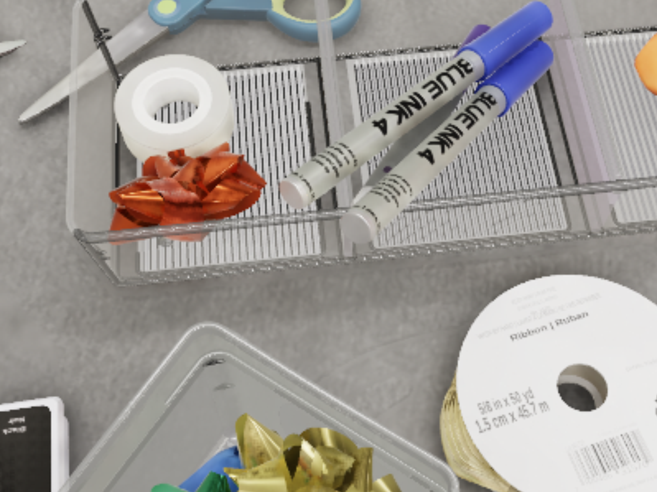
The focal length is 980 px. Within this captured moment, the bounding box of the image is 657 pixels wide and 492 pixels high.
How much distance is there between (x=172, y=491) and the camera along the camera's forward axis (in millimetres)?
321

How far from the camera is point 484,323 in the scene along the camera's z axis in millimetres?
398

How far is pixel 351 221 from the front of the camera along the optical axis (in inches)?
14.17

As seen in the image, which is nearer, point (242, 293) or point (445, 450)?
point (445, 450)

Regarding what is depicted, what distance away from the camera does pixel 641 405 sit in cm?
38.0

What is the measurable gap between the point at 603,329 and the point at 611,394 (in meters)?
0.028

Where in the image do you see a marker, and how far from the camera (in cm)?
(321, 176), 38.4 cm

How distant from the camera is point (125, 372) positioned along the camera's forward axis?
416 millimetres

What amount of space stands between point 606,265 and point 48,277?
24.8 cm

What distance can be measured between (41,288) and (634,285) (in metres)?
0.262

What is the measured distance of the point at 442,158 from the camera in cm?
39.4

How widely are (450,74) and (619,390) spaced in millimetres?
152

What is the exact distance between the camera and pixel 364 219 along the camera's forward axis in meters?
0.356

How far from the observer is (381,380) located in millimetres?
411

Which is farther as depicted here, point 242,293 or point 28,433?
point 242,293

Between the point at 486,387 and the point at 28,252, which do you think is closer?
the point at 486,387

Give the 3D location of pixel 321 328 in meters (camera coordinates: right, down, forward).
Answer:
(-0.003, 0.035, 0.423)

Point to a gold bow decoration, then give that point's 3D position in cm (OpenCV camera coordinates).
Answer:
(315,463), at (-0.4, 6.6, 29.6)

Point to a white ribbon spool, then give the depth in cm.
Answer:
(575, 456), 37.0 cm

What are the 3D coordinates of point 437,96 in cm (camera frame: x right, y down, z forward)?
(4.7, -6.4, 42.0)

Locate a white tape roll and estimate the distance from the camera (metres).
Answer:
[152,92], 0.463 metres
